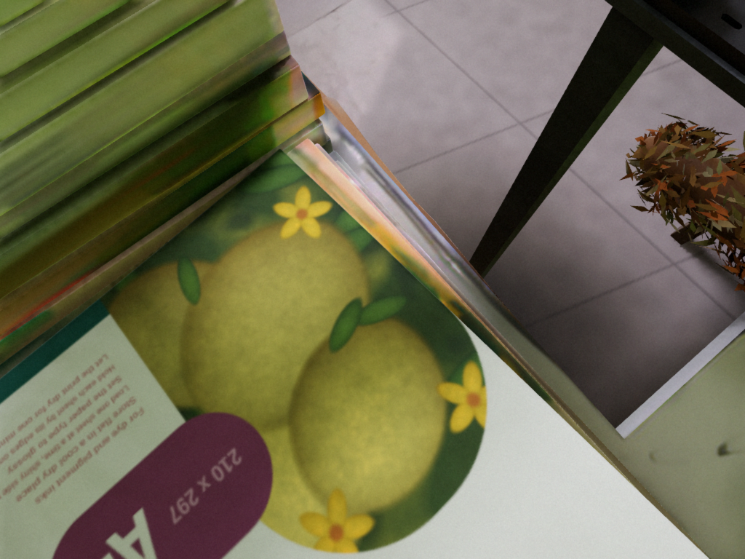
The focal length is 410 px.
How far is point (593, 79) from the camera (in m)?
0.38
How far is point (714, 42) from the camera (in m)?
0.27
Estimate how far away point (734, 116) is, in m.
1.25
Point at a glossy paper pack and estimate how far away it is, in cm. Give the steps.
Position in the image: (198, 140)
Opposite edges: (132, 155), (158, 195)
Apparent span = √((158 - 132)² + (195 - 155)²) = 48 px
Physical span ≈ 2.4 cm
Distance from the camera = focal length × physical span / apparent span = 410 × 2.4 / 48 = 20.5 cm
